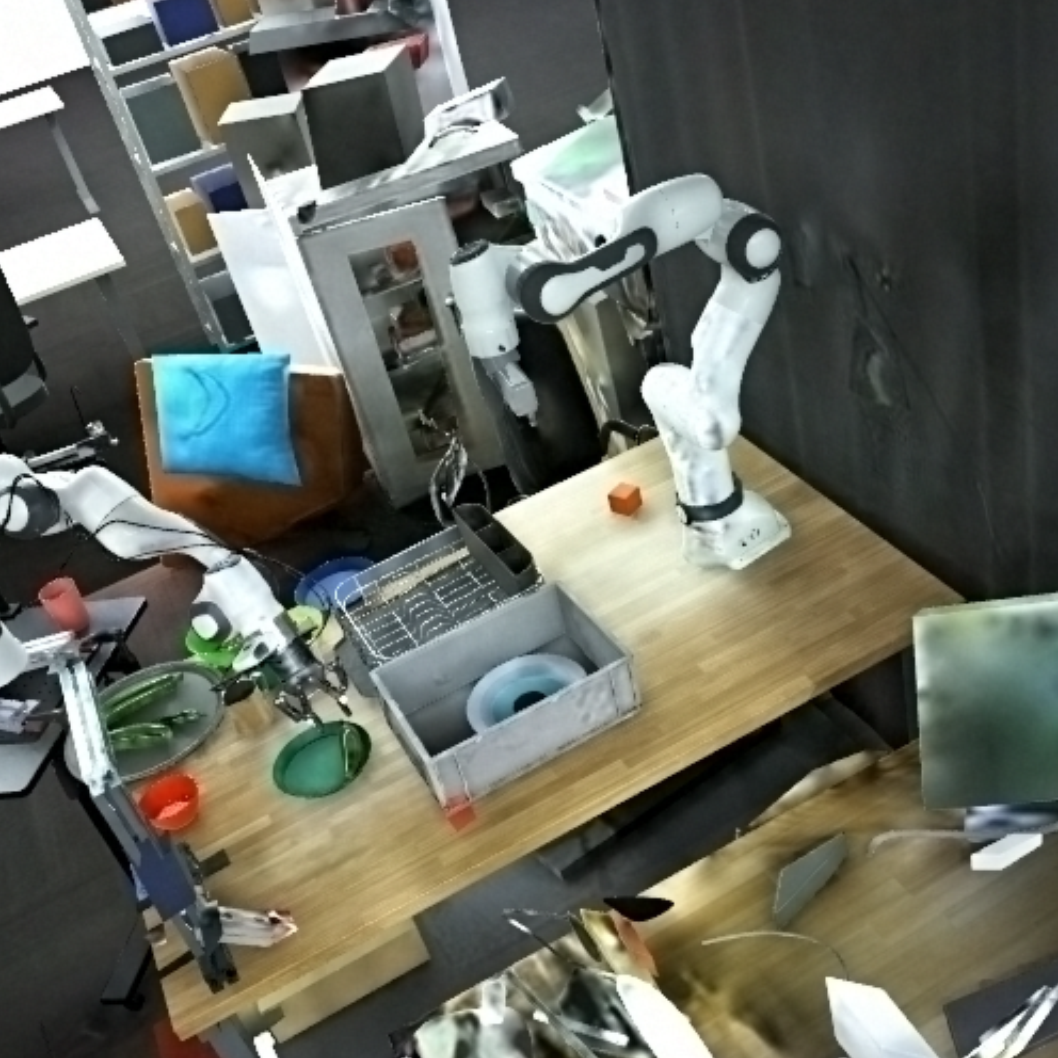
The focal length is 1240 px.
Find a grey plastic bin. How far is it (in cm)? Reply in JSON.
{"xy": [493, 756], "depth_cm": 207.0}
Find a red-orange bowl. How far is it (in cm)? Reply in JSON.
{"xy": [171, 786], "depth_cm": 222.9}
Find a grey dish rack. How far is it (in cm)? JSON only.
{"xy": [391, 574], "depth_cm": 253.8}
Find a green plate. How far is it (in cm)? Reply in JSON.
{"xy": [316, 751], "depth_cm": 226.8}
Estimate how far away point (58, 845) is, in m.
3.348
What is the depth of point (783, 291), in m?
2.466
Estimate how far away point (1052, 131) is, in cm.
165.0
